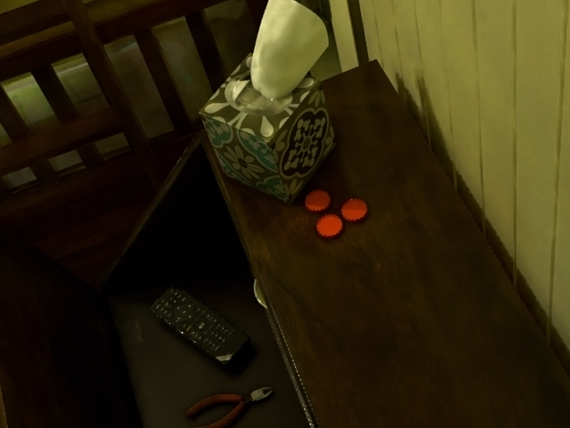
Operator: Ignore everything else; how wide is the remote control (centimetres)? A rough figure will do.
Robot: That'd be about 5 cm.
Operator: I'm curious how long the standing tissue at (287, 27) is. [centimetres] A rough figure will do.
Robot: Somewhere around 12 cm.
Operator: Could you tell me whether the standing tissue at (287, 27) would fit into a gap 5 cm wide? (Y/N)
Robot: N
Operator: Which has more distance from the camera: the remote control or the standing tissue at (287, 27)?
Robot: I'd go with the remote control.
